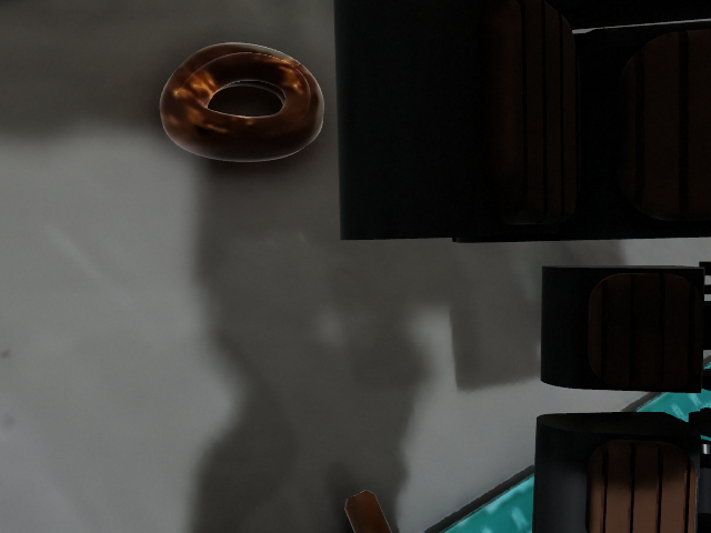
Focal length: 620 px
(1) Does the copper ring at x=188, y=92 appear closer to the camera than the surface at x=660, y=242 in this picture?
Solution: Yes
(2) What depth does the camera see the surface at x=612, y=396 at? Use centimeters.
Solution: 17.6 cm
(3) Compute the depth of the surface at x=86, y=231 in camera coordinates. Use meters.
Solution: 0.133 m
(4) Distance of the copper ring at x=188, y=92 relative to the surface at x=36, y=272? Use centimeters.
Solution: 5.4 cm
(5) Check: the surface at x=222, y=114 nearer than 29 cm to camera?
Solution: Yes
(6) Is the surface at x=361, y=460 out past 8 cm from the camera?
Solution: Yes
